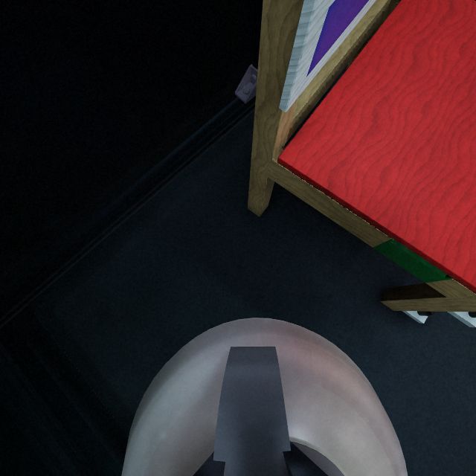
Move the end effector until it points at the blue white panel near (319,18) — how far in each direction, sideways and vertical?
right by 1.1 inches, up by 4.8 inches
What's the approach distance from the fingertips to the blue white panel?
~2.6 inches
